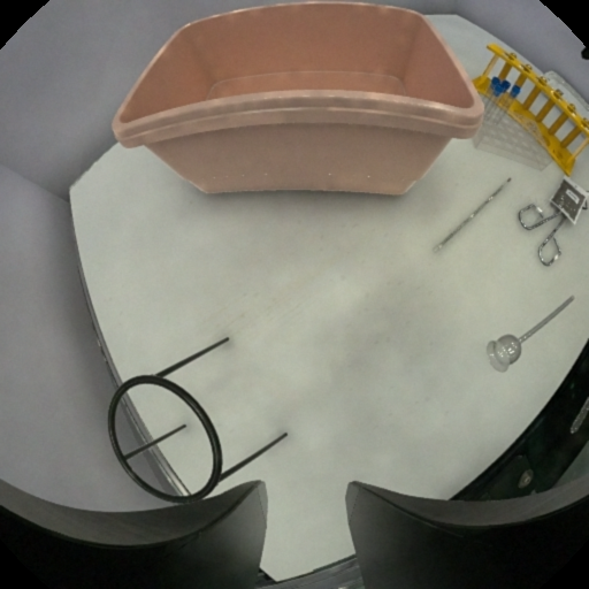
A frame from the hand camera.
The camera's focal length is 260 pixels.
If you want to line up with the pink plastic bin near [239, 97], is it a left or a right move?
left

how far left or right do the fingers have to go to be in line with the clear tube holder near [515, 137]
298 mm to the right

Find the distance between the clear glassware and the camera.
189 mm

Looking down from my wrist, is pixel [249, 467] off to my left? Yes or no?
yes

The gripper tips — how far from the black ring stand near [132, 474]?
122 mm

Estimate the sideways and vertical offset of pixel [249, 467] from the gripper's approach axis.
50 mm to the left, 138 mm down

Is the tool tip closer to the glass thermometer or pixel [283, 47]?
the glass thermometer

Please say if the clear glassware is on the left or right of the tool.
right

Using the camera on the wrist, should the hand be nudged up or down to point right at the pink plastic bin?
up

